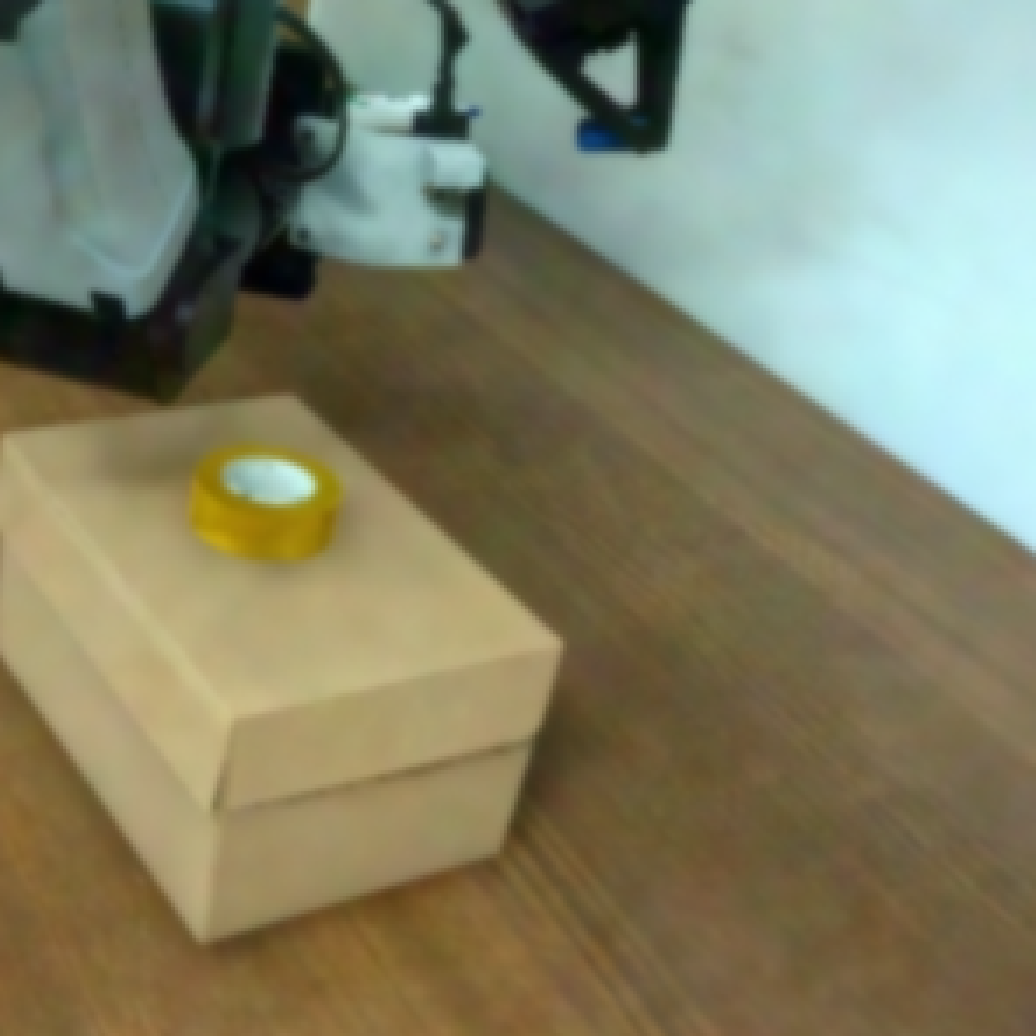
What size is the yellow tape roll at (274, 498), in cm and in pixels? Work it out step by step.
Actual size ≈ 5.5 cm
Edges: (192, 493), (338, 514)
Apparent size = √((338 - 192)² + (514 - 493)²) = 148 px
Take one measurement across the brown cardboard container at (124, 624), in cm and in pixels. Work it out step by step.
Actual size ≈ 22.0 cm
Edges: (120, 416), (435, 871)
Apparent size = √((435 - 120)² + (871 - 416)²) = 553 px
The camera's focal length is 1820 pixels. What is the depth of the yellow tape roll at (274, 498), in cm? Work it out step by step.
Distance from the camera = focal length · actual size / apparent size = 1820 · 5.5 / 148 = 67.6 cm
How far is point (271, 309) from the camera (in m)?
1.10
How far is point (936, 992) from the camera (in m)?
0.67
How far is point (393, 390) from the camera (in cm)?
103.1
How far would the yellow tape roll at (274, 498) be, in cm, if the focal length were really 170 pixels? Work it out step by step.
Distance from the camera = focal length · actual size / apparent size = 170 · 5.5 / 148 = 6.3 cm
